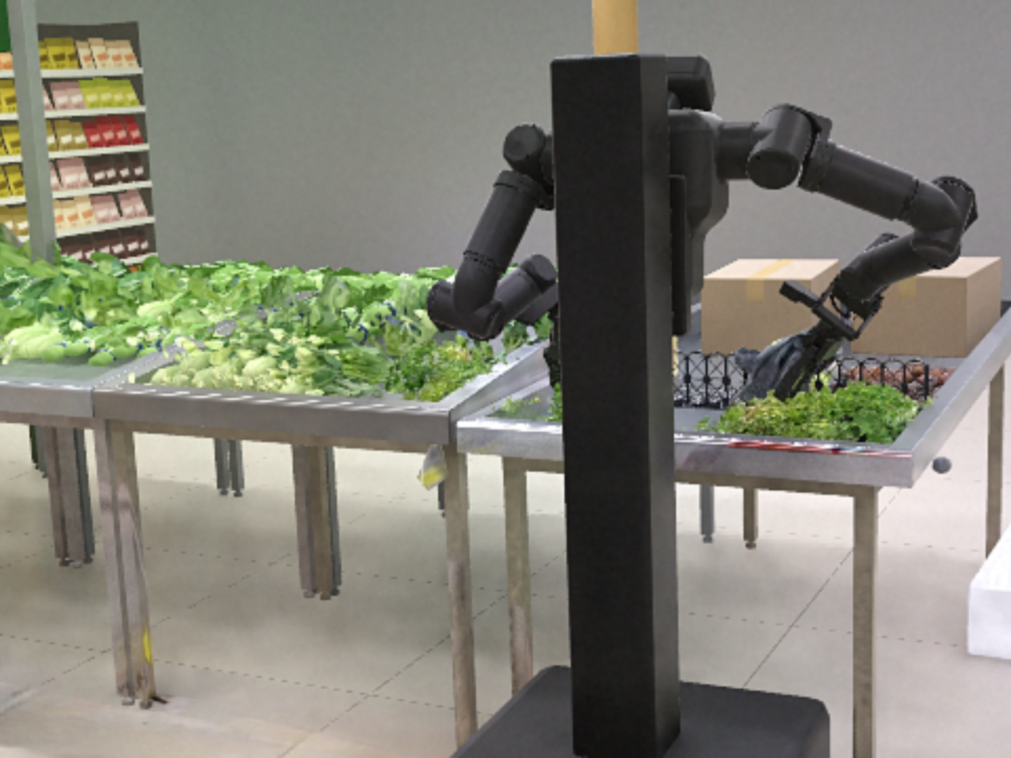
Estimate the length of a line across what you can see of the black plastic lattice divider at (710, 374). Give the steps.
Real span: about 11.4 cm
Endpoints: (709, 408), (711, 356)
Span in the image = sqrt((711 - 709)^2 + (408 - 356)^2) = 52 px
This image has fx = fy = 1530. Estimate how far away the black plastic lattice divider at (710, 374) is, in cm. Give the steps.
Depth = focal length * real span / span in the image = 1530 * 11.4 / 52 = 335.4 cm
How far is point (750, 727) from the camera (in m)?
2.713
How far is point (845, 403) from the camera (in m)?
2.967
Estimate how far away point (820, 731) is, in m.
2.746
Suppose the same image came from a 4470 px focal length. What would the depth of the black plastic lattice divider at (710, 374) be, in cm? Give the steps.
Depth = focal length * real span / span in the image = 4470 * 11.4 / 52 = 980.0 cm
